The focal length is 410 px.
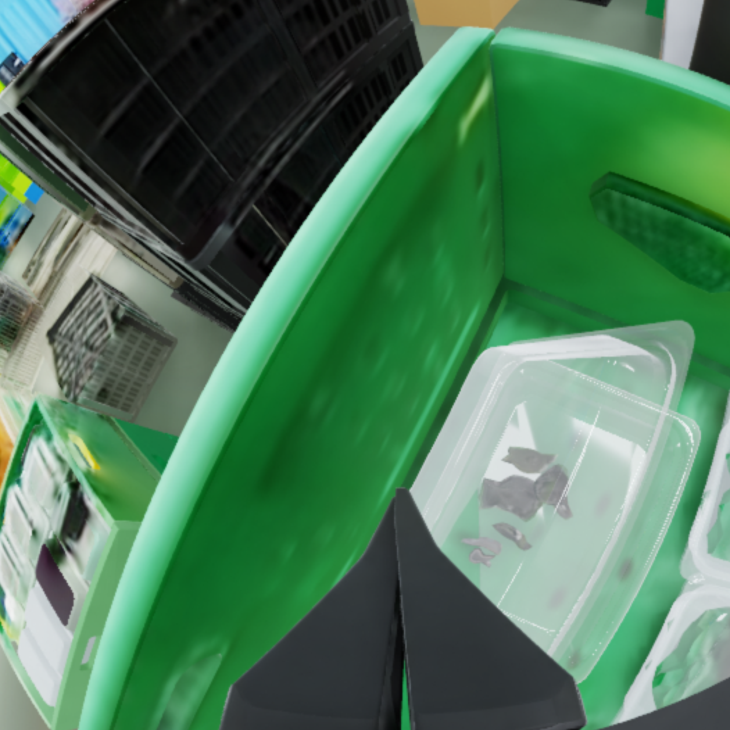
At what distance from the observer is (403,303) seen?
0.137 m

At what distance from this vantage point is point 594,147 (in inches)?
4.83

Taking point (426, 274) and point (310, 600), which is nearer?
point (426, 274)

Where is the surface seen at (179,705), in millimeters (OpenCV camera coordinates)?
(-83, 144, 119)

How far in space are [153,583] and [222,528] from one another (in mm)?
24

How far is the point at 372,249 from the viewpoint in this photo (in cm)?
10.6

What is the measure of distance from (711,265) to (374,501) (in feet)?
0.649

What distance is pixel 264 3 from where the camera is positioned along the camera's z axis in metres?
0.321

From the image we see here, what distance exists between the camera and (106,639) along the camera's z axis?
0.080 m

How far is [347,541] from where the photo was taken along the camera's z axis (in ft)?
0.634

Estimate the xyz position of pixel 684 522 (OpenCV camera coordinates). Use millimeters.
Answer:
(203, 108, 193)

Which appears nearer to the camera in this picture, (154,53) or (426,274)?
(426,274)

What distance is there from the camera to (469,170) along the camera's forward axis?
140mm

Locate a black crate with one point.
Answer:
(244, 7)

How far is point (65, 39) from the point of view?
0.648 feet

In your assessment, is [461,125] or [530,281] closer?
[461,125]

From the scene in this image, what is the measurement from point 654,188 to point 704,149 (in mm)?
31

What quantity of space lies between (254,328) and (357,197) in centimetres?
4.0
